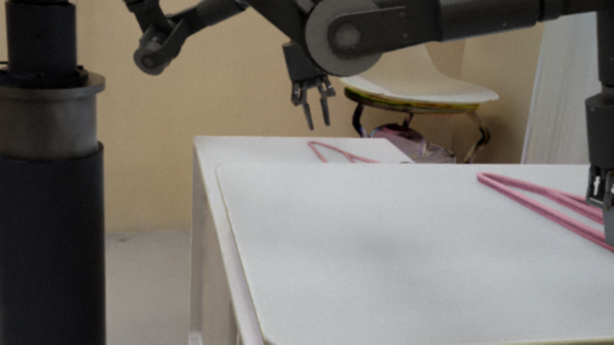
estimated depth of the pink hanger at <315, 149>: 167.7 centimetres
the spot at pixel <99, 235> z distance from camera: 117.1 centimetres
the spot at pixel <152, 22> z distance from camera: 157.3 centimetres
the spot at pixel <215, 306> minus the spot at pixel <38, 318> depth: 40.9 centimetres
